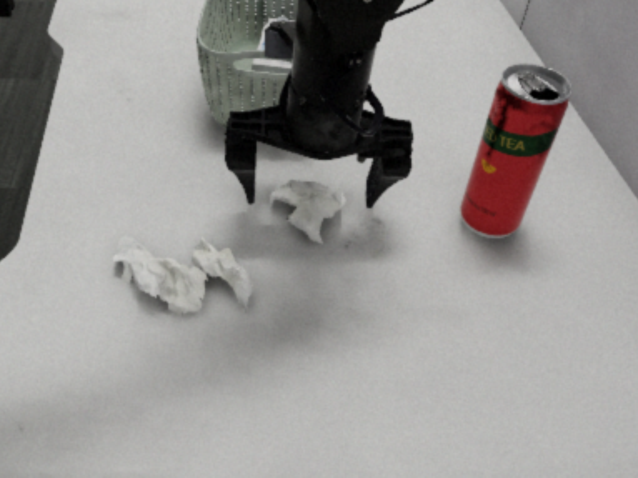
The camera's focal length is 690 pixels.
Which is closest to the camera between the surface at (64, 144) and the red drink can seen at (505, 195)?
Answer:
The red drink can seen at (505, 195).
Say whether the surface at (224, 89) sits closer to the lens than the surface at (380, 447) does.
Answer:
Nope.
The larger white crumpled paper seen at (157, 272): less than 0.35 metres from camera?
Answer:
Nope.
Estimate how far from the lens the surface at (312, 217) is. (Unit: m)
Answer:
Approximately 0.592 metres.
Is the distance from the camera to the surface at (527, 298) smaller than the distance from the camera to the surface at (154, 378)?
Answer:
Nope.
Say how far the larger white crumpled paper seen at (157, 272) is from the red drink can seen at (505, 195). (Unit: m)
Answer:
Approximately 0.292 metres.
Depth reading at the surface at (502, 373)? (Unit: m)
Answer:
Approximately 0.515 metres.
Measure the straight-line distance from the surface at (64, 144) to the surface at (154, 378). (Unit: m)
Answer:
Approximately 0.292 metres.
